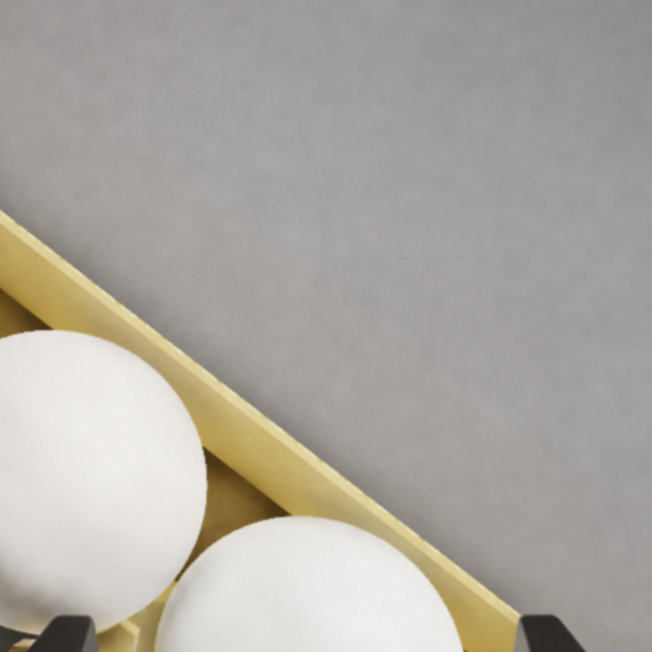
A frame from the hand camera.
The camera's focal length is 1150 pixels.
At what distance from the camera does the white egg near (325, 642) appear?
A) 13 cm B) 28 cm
A) 13 cm
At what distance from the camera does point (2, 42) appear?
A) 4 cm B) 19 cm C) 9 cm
B) 19 cm
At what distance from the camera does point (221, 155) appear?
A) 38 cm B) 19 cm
B) 19 cm
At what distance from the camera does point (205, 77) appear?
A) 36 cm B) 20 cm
B) 20 cm
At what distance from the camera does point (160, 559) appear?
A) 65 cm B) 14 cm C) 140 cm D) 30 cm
B) 14 cm
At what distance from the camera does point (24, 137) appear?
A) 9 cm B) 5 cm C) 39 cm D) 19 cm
D) 19 cm
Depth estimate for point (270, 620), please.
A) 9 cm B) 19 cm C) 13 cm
C) 13 cm
